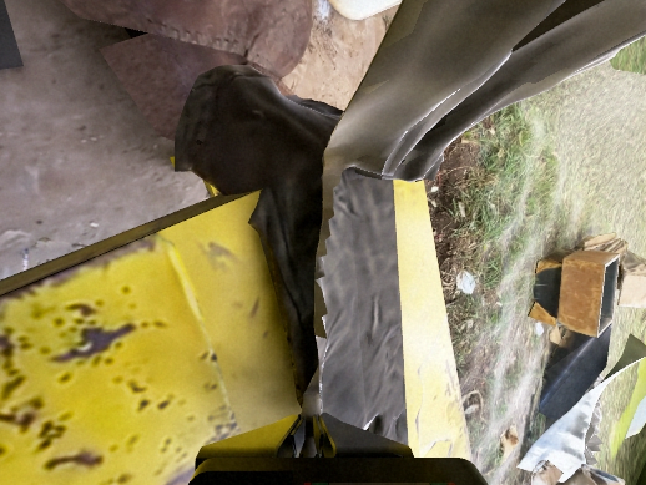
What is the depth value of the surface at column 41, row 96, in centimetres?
About 47.9 centimetres.
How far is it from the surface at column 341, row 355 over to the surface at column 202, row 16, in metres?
About 0.490 metres.
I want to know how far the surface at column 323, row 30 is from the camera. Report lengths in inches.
About 39.8 inches.
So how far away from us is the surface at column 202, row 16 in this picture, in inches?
About 17.6 inches.
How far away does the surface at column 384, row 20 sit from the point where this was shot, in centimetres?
About 116.0 centimetres.
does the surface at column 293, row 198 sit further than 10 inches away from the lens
No.
